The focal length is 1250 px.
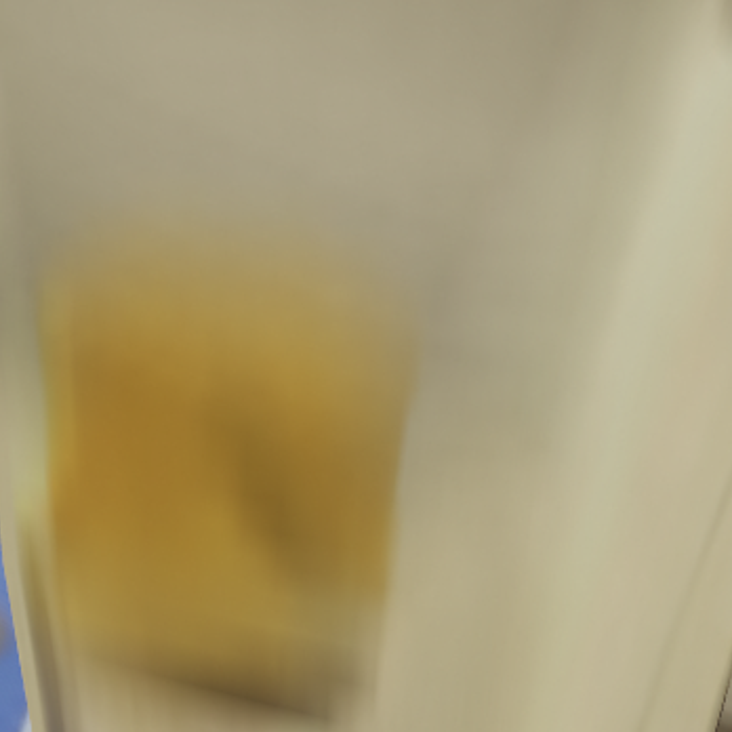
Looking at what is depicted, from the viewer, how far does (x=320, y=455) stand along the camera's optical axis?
1.75 inches

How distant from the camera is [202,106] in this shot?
46mm

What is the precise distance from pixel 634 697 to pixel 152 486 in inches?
0.89

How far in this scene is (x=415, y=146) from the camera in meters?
0.042

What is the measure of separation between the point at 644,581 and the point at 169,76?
0.027 metres

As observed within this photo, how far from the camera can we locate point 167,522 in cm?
4.8

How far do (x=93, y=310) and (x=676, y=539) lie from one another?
0.083 feet

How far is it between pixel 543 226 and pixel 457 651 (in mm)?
15

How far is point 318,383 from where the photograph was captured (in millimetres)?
44

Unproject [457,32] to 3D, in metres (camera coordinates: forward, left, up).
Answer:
(0.041, -0.003, 0.011)

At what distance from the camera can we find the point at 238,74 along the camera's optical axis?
0.147ft

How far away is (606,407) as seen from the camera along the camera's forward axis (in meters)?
0.044

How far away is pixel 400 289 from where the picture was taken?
4.2cm

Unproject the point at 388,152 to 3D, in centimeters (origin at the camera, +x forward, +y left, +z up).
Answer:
(4.3, -0.1, 0.7)

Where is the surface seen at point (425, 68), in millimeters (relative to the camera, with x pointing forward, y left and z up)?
(42, -2, 10)

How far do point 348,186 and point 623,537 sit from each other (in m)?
0.017

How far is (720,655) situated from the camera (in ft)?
0.207
